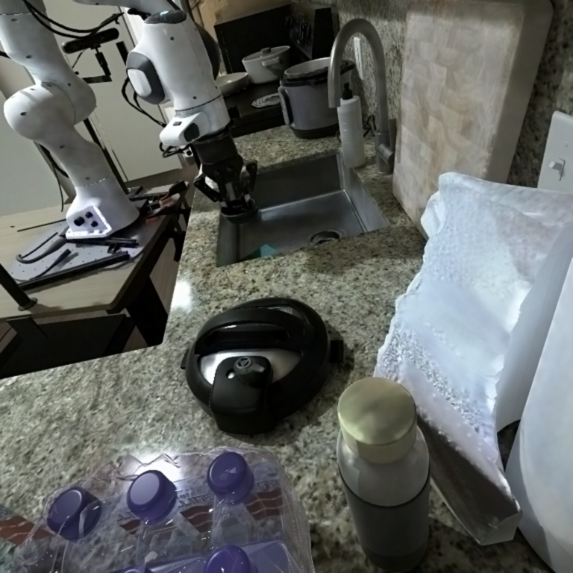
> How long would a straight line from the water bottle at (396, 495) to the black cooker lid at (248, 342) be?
13.0in.
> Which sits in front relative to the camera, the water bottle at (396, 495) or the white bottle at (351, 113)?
The water bottle.
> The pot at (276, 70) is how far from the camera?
73.5in.
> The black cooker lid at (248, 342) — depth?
21.6in.
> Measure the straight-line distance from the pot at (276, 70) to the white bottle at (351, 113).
43.5in.
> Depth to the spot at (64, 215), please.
55.5in.
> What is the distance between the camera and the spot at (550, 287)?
12.2in.
